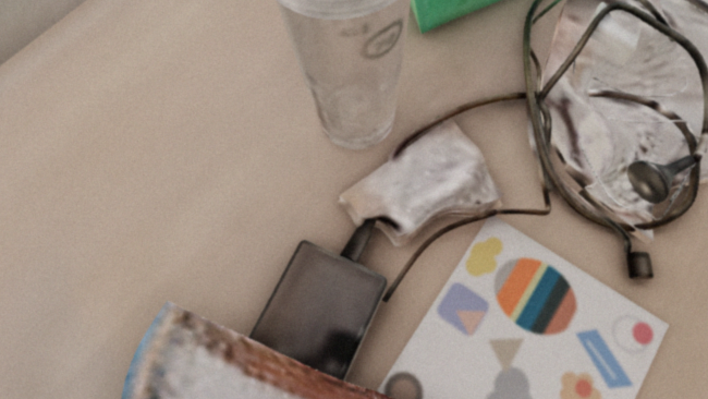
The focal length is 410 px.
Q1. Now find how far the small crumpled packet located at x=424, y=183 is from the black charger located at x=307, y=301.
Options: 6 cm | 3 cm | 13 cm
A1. 13 cm

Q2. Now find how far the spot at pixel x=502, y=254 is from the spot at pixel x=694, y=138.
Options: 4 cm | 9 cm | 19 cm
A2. 19 cm

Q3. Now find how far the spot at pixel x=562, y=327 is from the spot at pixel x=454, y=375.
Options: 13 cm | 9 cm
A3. 9 cm

